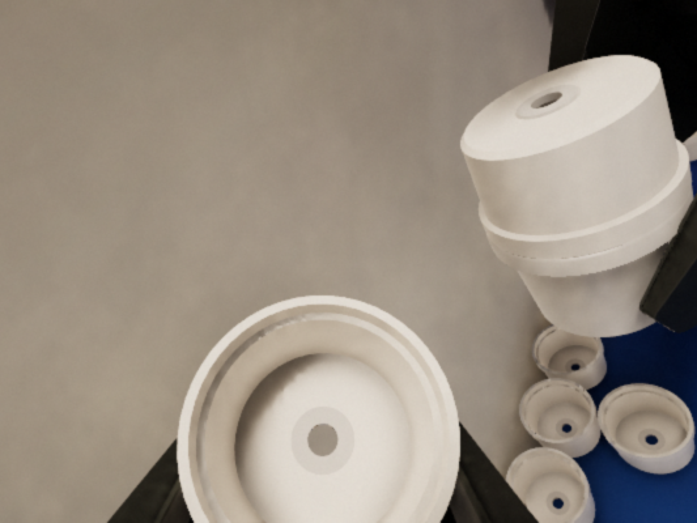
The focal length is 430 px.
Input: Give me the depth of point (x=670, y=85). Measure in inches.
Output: roughly 5.6 inches
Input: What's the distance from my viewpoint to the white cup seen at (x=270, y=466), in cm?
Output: roughly 9.8 centimetres
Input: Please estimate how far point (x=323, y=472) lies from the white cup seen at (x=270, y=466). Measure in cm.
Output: roughly 1.2 centimetres
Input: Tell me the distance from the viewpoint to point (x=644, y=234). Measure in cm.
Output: roughly 9.9 centimetres
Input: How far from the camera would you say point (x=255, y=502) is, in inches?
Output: roughly 3.7 inches
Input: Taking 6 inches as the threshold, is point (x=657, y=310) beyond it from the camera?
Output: no
